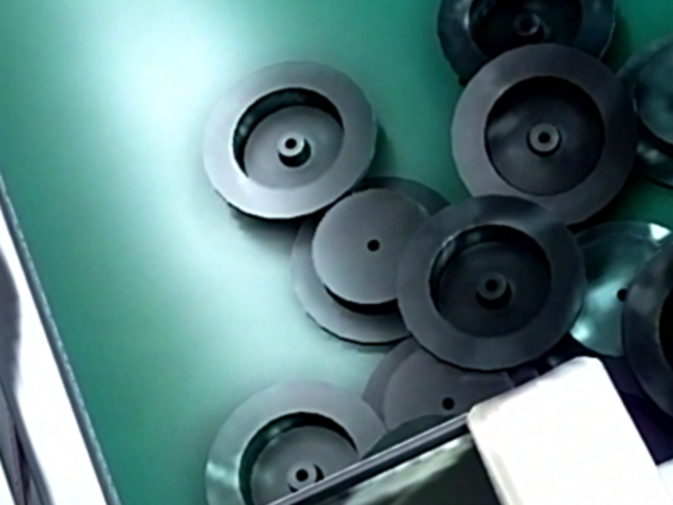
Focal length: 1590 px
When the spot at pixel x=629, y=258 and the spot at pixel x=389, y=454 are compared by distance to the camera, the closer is the spot at pixel x=389, y=454.
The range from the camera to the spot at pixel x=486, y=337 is 34.2 cm.
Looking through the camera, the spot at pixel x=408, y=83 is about 38.5 cm away.
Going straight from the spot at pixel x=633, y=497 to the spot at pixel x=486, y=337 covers 14.9 cm.
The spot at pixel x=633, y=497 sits 19.3 cm from the camera.
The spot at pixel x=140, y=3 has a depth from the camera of 41.0 cm.
